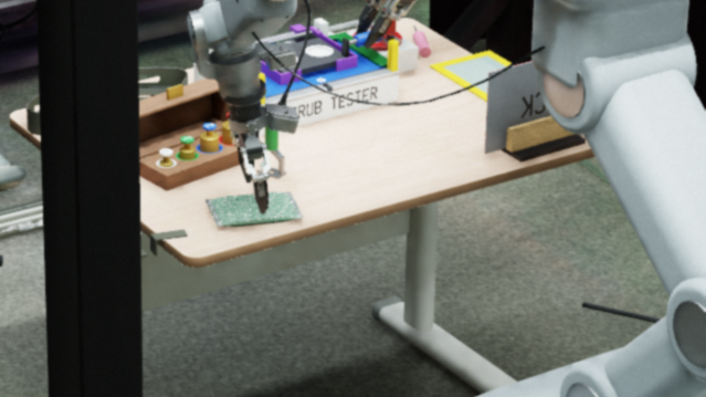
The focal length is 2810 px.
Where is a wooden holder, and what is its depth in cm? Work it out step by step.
Location: (524, 144)
Endpoints: (535, 120), (545, 154)
Size in the image = √((545 − 535)² + (154 − 120)²) = 35 px
True size ≈ 5.7 cm
Distance = focal length × true size ÷ size in the image = 2810 × 5.7 ÷ 35 = 457.6 cm
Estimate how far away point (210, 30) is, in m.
4.080
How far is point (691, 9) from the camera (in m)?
5.633
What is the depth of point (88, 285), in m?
2.989
